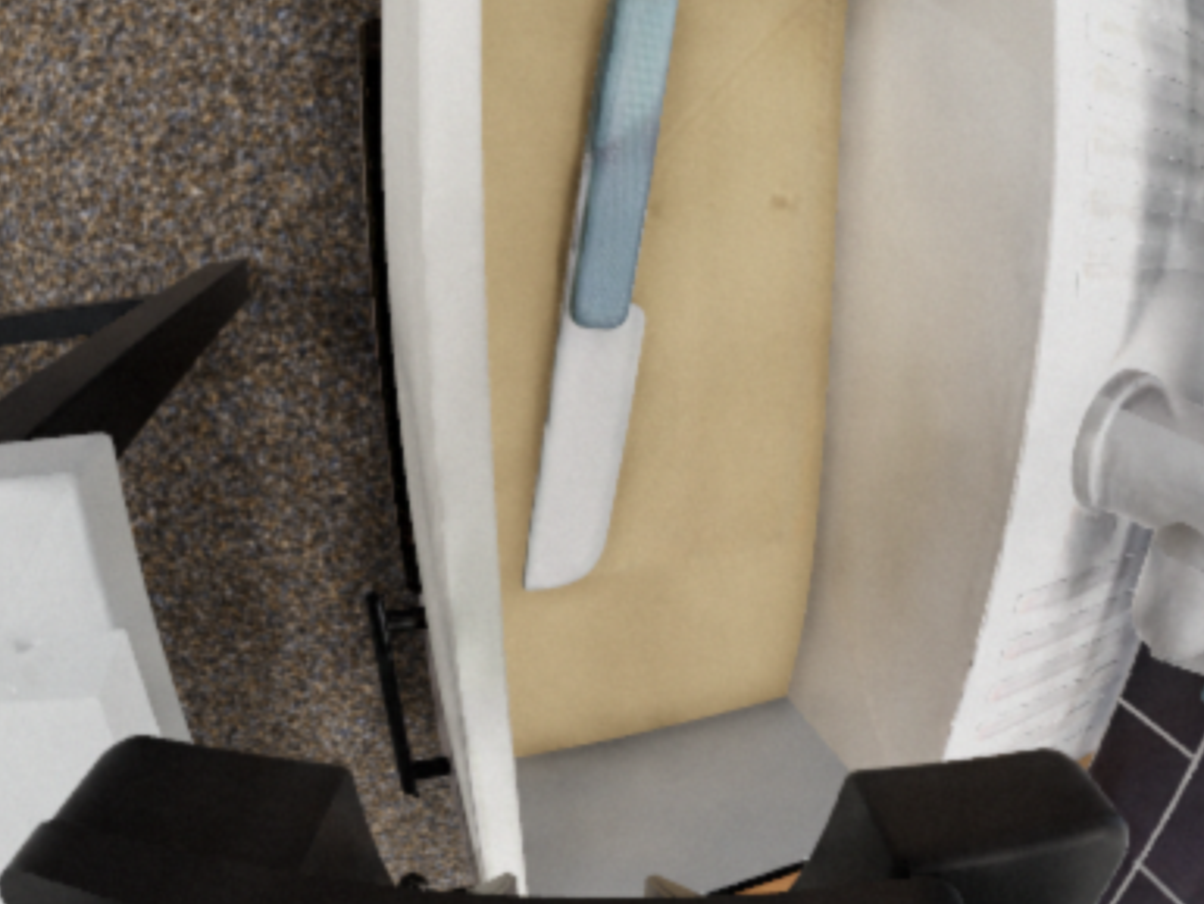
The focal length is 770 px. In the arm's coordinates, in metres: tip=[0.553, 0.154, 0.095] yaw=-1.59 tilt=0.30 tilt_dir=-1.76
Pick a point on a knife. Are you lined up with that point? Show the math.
Knife: pixel (580, 495)
Going straight down, the gripper lands at: (467, 573)
Error right in the image ≈ 0.039 m
Error up in the image ≈ 0.029 m
Image right, in the arm's axes = (cos(yaw), sin(yaw)) = (cos(-1.59), sin(-1.59)) = (-0.019, -1.000)
Image up, in the arm's axes = (-sin(yaw), cos(yaw)) = (1.000, -0.019)
Move = error right × image right + error up × image up = 0.039 × (-0.019, -1.000) + 0.029 × (1.000, -0.019) = (0.028, -0.040) m
Goal = tip + move = (0.553, 0.154) + (0.028, -0.040) = (0.581, 0.114) m
Distance to move = √(0.028² + (-0.040)²) = 0.049 m
Lined up (within 0.02 m)? 0.049 ≥ 0.02, so no
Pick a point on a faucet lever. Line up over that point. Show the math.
Faucet lever: pixel (1193, 599)
Going straight down, the gripper lands at: (467, 573)
Error right in the image ≈ 0.177 m
Error up in the image ≈ 0.039 m, ignoring height (the point only appears below the landing spot because of the viewpoint)
Image right, in the arm's axes = (cos(yaw), sin(yaw)) = (cos(-1.59), sin(-1.59)) = (-0.019, -1.000)
Image up, in the arm's axes = (-sin(yaw), cos(yaw)) = (1.000, -0.019)
Move = error right × image right + error up × image up = 0.177 × (-0.019, -1.000) + 0.039 × (1.000, -0.019) = (0.036, -0.178) m
Goal = tip + move = (0.553, 0.154) + (0.036, -0.178) = (0.589, -0.024) m
Distance to move = √(0.036² + (-0.178)²) = 0.182 m
Lined up before moving (within 0.02 m)? 0.182 ≥ 0.02, so no
